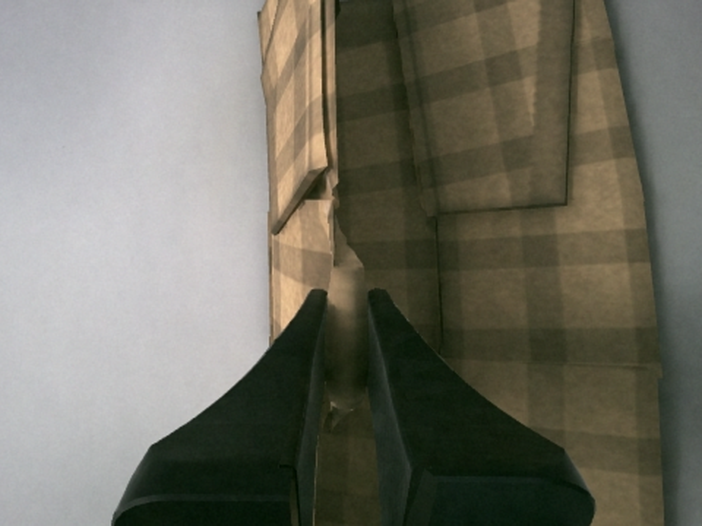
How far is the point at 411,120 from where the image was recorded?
190 millimetres

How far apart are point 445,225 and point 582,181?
5.9 cm

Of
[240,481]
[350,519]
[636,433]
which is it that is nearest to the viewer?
[240,481]

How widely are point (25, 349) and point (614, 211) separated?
1.141ft

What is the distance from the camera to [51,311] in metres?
0.252

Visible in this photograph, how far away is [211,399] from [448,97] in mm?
199

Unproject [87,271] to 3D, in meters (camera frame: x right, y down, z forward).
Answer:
(-0.171, 0.005, 0.247)

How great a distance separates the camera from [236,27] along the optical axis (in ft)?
0.770

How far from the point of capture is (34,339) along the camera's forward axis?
25.4cm

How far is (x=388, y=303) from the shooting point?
0.109 meters

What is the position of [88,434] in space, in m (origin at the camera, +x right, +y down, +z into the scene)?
(-0.161, 0.106, 0.236)

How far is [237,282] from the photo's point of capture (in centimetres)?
21.9

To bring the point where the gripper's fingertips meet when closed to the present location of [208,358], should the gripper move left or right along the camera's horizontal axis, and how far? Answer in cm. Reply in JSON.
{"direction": "left", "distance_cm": 8.0}

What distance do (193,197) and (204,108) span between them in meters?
0.055

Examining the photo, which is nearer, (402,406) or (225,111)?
(402,406)

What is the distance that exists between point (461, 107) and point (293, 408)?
16.2 cm

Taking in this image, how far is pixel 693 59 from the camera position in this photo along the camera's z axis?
6.81 inches

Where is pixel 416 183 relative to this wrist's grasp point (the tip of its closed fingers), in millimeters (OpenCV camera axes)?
(33, -55, 68)

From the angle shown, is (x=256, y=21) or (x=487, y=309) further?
(x=256, y=21)

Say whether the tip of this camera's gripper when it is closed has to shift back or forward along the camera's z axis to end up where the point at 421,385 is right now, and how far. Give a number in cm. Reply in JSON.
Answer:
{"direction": "back", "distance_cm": 4.6}

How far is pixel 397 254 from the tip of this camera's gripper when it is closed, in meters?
0.073

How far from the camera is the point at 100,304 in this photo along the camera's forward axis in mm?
242

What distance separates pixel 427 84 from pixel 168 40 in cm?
17.4

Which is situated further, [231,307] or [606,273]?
[231,307]

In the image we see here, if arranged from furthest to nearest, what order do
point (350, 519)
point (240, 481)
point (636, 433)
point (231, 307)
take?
point (231, 307), point (350, 519), point (636, 433), point (240, 481)

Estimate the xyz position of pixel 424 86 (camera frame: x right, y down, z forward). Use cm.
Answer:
(3.5, -8.4, 18.7)

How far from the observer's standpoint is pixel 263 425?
62mm
